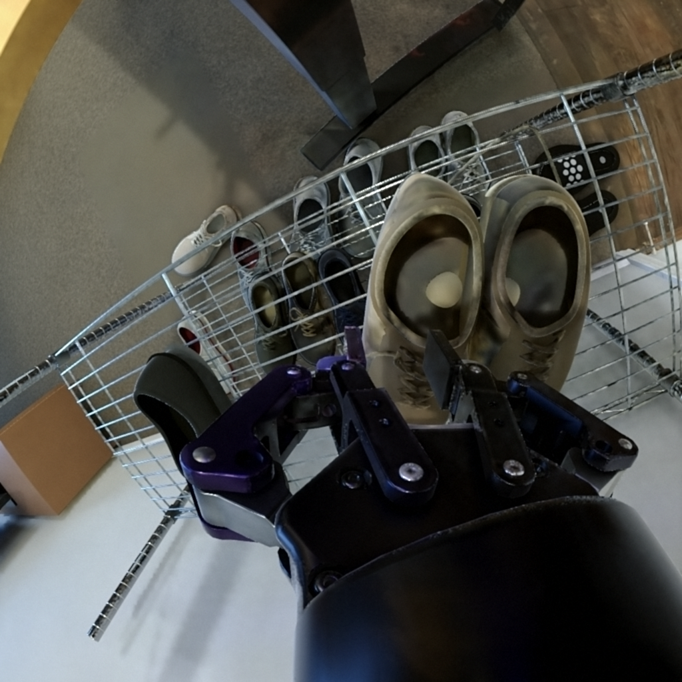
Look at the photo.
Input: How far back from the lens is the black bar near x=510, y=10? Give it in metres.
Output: 0.200
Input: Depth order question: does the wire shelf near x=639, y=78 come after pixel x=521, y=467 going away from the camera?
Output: yes
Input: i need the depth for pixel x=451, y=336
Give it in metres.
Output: 0.320
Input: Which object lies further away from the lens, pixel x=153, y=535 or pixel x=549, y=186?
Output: pixel x=153, y=535
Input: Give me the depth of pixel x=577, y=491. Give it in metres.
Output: 0.071
